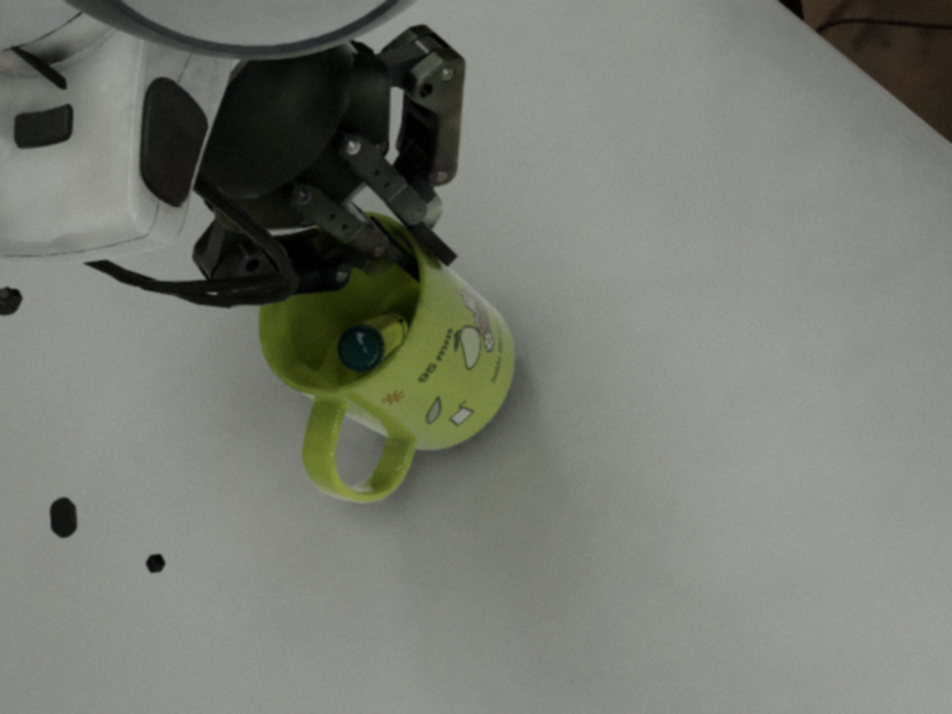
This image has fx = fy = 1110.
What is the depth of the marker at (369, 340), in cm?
44.4
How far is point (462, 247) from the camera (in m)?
0.607
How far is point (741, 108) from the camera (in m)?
0.574
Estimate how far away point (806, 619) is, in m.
0.468
